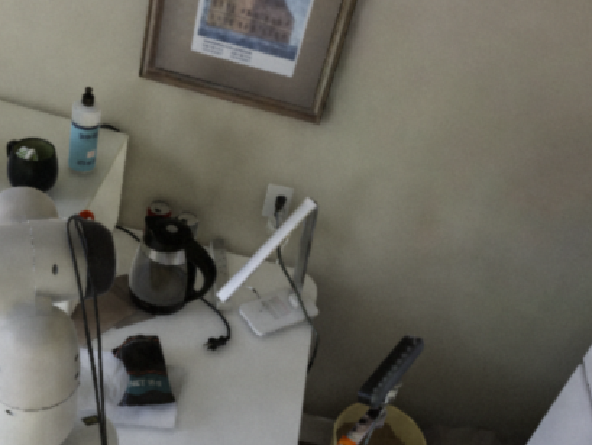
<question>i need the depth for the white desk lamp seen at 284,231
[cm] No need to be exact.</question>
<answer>approx. 194cm</answer>
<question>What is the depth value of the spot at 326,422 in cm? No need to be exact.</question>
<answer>approx. 272cm</answer>
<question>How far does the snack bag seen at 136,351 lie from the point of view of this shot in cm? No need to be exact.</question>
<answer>approx. 188cm</answer>
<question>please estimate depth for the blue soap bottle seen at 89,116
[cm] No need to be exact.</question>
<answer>approx. 183cm</answer>
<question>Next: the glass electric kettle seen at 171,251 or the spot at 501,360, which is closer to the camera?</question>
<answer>the glass electric kettle seen at 171,251</answer>
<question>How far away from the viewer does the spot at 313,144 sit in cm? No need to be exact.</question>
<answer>approx. 207cm</answer>
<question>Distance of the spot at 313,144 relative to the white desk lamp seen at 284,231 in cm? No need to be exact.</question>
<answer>approx. 26cm</answer>
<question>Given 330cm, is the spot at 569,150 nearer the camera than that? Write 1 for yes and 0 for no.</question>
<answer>1</answer>
